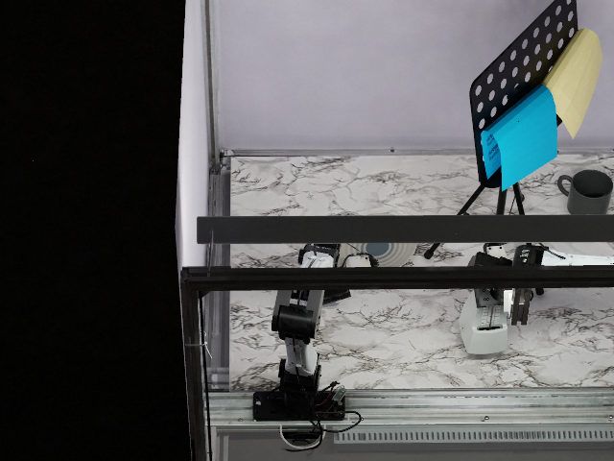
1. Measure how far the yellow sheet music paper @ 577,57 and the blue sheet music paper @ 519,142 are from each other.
0.27 m
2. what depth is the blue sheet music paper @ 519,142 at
4.00 m
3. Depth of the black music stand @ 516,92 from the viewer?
4.11 m
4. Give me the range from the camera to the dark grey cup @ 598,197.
4.50 m
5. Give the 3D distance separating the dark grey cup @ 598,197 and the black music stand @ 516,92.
0.50 m
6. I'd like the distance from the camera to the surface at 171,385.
5.18 m
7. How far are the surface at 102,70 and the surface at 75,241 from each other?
0.70 m
